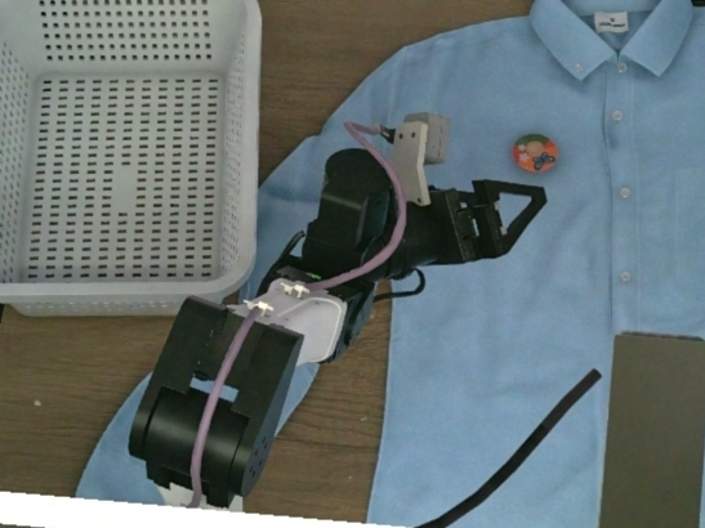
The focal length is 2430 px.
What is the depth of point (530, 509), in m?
2.164
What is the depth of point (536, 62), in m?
2.399
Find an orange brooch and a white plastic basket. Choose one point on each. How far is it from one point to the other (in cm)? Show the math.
Orange brooch: at (529, 150), depth: about 233.7 cm
White plastic basket: at (233, 240), depth: about 222.1 cm
Offset across the image: about 29.0 cm
Depth offset = 233.7 - 222.1 = 11.6 cm
Total distance = sqrt(offset across the image^2 + depth offset^2) = sqrt(29.0^2 + 11.6^2) = 31.2 cm
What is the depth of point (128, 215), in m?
2.312
